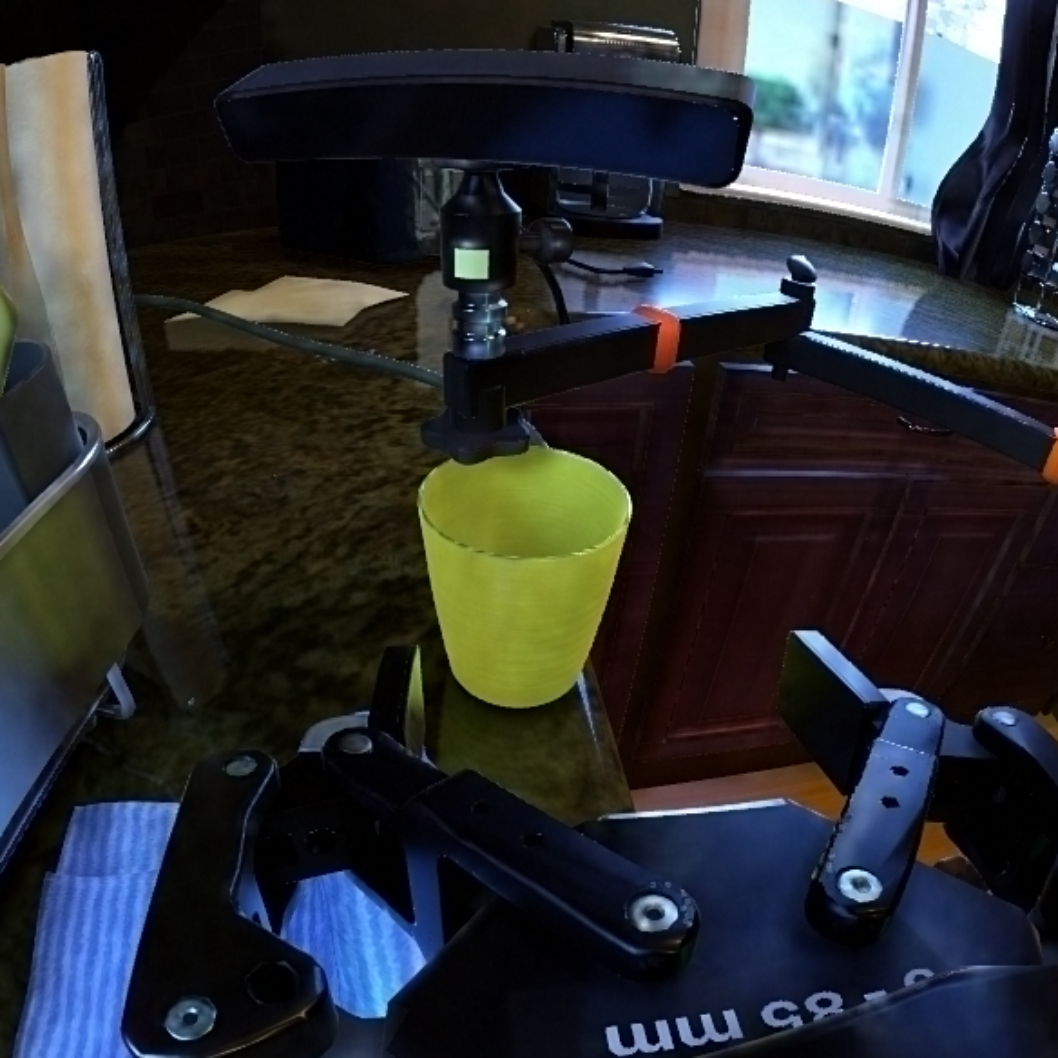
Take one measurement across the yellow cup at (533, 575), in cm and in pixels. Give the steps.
Real span: about 6.6 cm
Endpoints: (433, 592), (617, 562)
Apparent span = sqrt((617 - 433)^2 + (592 - 562)^2) = 186 px
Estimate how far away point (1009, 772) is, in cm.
10.9
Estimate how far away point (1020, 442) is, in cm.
30.6
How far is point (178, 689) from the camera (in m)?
0.29
